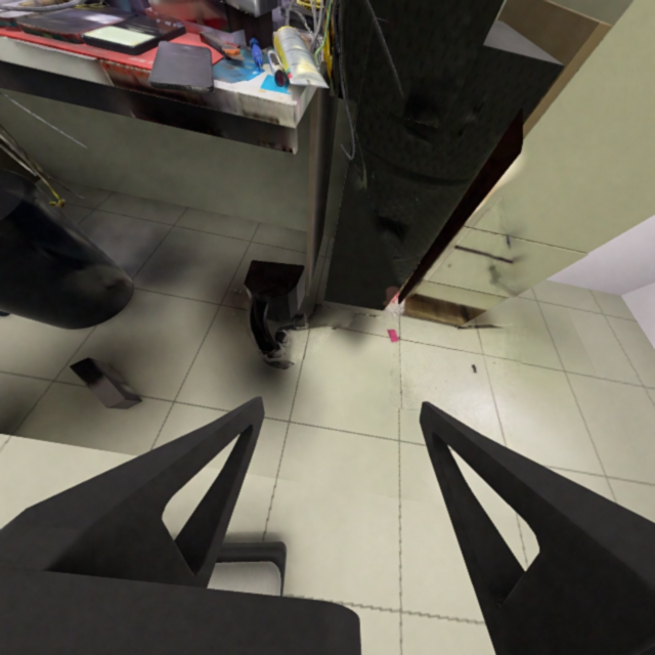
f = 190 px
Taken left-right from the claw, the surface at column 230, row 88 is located 164 millimetres to the left.
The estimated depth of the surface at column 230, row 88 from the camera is 274 millimetres.
